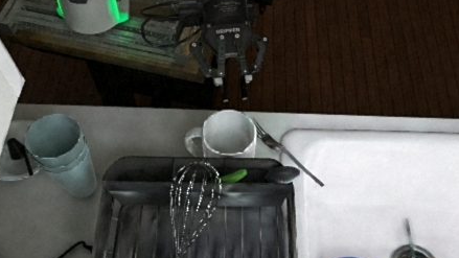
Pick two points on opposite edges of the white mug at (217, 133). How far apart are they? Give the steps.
Physical span ≈ 12.4 cm
Opposite edges: (187, 133), (255, 133)
Span in the image = 255 - 187 = 68 px
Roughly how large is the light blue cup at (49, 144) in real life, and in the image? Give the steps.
Physical span ≈ 9.1 cm
Opposite edges: (36, 158), (75, 119)
Span in the image = √((75 - 36)² + (158 - 119)²) = 55 px
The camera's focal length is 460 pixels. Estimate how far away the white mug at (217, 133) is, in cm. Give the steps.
Distance = focal length · physical span / span in the image = 460 · 12.4 / 68 = 83.9 cm
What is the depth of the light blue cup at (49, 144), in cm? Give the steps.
Distance = focal length · physical span / span in the image = 460 · 9.1 / 55 = 76.1 cm
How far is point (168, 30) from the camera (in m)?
1.220
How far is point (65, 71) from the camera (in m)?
2.179
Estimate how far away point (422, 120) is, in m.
1.008
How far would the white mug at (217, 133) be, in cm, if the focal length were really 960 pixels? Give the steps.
Distance = focal length · physical span / span in the image = 960 · 12.4 / 68 = 175.1 cm
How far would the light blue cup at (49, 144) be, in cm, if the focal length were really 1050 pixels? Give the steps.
Distance = focal length · physical span / span in the image = 1050 · 9.1 / 55 = 173.7 cm
